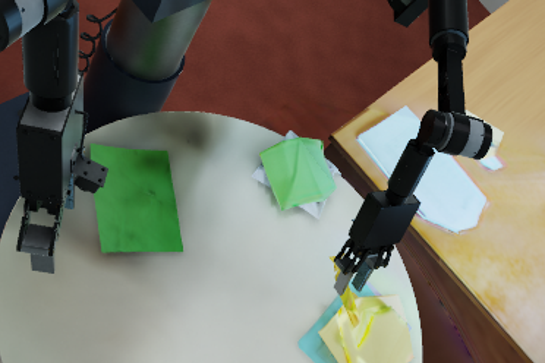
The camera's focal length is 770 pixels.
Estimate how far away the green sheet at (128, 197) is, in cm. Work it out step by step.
Real size ≈ 14.5 cm
Edge pixels: (95, 200), (174, 194)
Apparent size = √((174 − 95)² + (200 − 194)²) = 79 px
Distance from the camera = focal length × real size / apparent size = 770 × 14.5 / 79 = 141.3 cm
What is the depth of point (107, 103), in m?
1.454
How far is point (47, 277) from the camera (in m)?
1.257
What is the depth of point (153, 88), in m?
1.413
